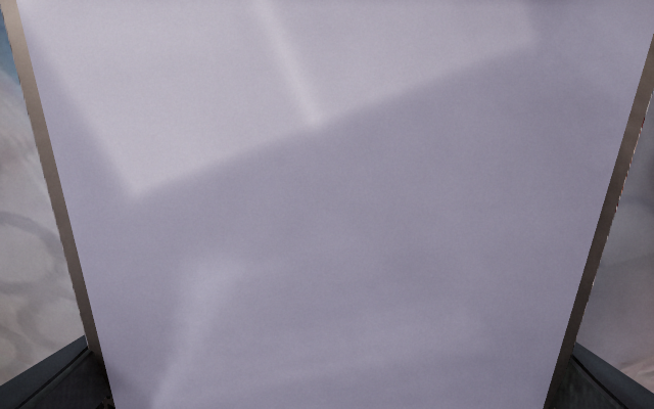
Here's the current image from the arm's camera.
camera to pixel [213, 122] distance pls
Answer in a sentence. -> Its depth is about 7 cm.
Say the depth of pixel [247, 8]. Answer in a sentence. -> The camera is 6 cm from pixel [247, 8].
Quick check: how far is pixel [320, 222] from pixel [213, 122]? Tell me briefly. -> About 2 cm, straight-line.
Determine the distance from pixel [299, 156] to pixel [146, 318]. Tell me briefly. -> Best guess: 4 cm.
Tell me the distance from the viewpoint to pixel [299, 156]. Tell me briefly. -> Roughly 7 cm.
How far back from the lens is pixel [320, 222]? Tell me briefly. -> Roughly 7 cm from the viewpoint.
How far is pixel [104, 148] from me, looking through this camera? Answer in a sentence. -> The depth is 7 cm.
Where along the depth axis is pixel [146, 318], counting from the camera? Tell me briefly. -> Close to 8 cm.
